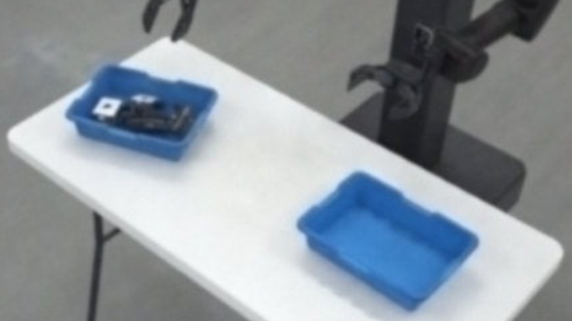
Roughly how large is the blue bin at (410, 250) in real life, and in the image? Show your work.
Real span ≈ 31.6 cm
Opposite edges: (324, 197), (449, 277)
Apparent span = √((449 − 324)² + (277 − 197)²) = 148 px
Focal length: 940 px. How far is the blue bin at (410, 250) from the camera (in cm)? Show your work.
Depth = focal length × real span ÷ apparent span = 940 × 31.6 ÷ 148 = 200.7 cm
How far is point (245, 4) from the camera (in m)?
4.126
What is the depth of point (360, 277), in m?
1.930
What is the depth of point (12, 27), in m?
4.016
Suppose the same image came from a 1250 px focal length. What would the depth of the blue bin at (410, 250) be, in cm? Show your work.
Depth = focal length × real span ÷ apparent span = 1250 × 31.6 ÷ 148 = 266.9 cm
